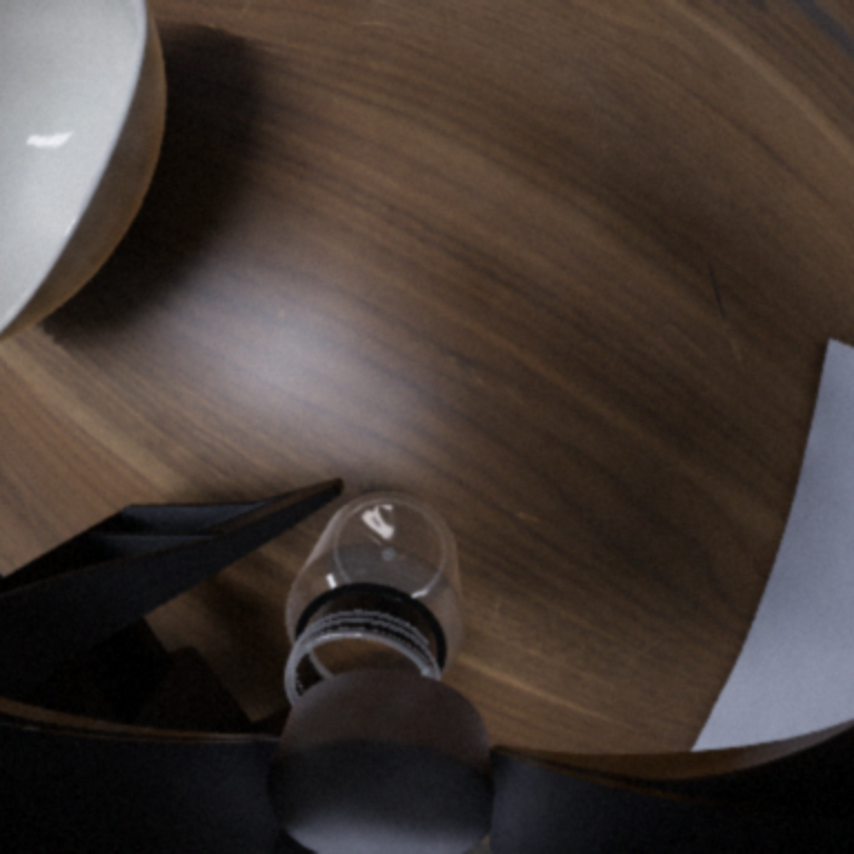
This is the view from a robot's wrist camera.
Along the tool axis, the white paper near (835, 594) sits beyond the tool tip by 9.5 centimetres.
The white paper is positioned to the gripper's right.
